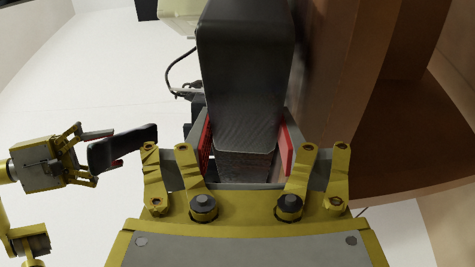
Question: Give the two-axis move, ignoring depth, that centers the gripper on the black handset at pixel [103, 148]. [centimetres] Answer in JSON. Count left and up as positive.
Answer: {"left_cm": 22.0, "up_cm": -11.7}

Question: would 20 cm of forward travel leave the gripper short of the black handset at pixel [103, 148]
Answer in JSON.
Answer: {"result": false}

